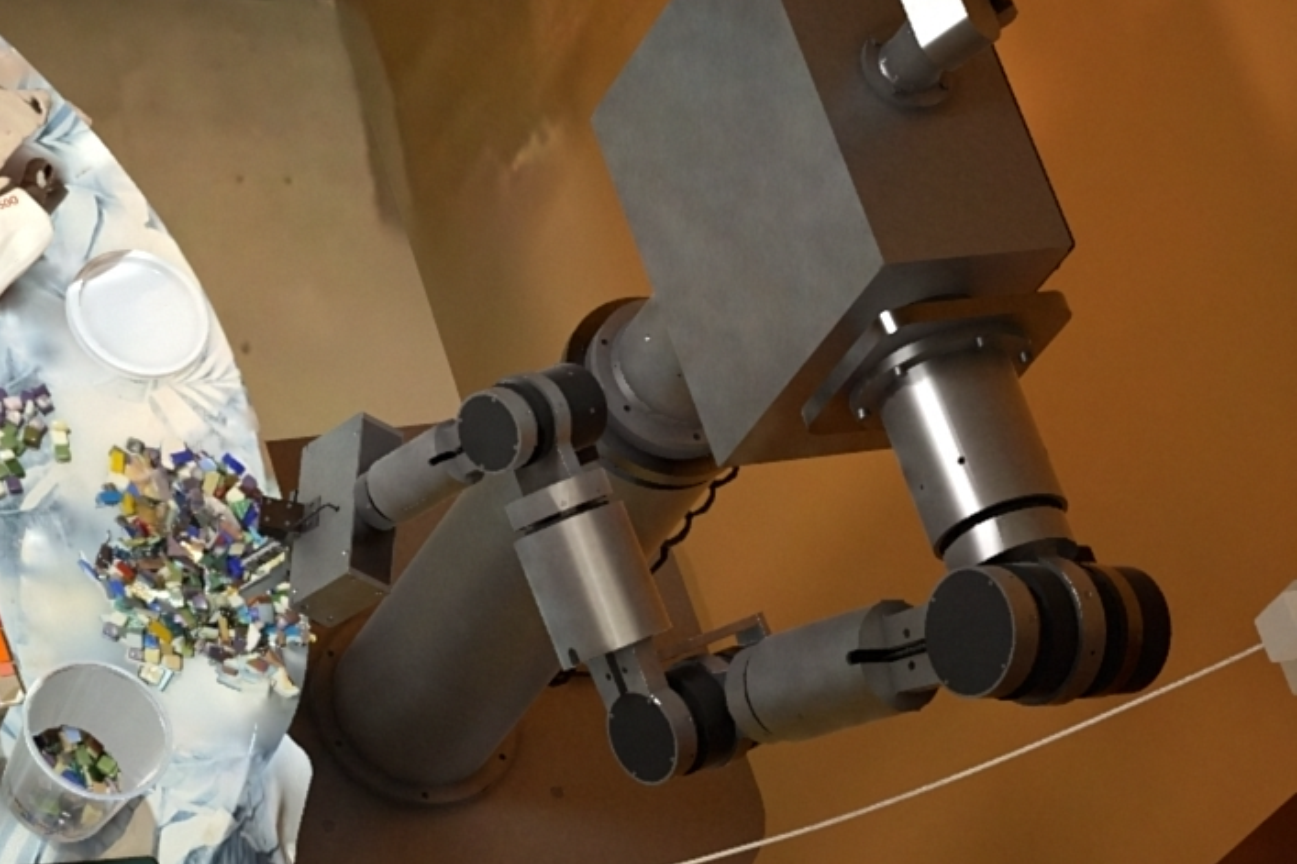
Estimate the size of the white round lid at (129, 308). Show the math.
Actual size ≈ 11.8 cm
Endpoints: (85, 264), (186, 365)
Apparent size = √((186 - 85)² + (365 - 264)²) = 143 px
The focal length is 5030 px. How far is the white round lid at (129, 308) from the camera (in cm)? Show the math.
Distance = focal length × actual size / apparent size = 5030 × 11.8 / 143 = 415.1 cm
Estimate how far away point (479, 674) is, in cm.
428.0
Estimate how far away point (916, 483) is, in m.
3.608
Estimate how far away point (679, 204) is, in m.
3.816
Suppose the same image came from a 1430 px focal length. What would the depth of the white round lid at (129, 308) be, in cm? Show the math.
Distance = focal length × actual size / apparent size = 1430 × 11.8 / 143 = 118.0 cm
